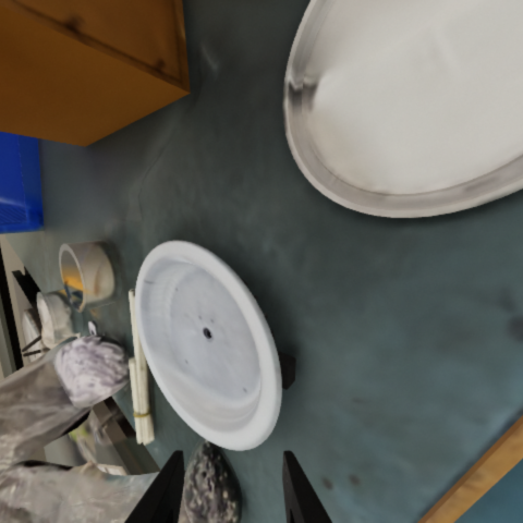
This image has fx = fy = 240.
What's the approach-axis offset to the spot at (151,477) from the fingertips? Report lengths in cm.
~10.6 centimetres
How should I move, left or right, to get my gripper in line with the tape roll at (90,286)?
left
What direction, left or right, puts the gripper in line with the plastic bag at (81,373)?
left
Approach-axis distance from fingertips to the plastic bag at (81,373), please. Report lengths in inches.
~7.8 inches
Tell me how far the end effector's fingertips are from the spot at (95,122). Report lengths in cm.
~28.7 centimetres
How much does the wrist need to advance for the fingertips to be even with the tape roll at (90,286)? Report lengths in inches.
~7.8 inches
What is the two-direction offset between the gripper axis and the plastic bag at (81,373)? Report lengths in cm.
left 20.8 centimetres, down 11.7 centimetres
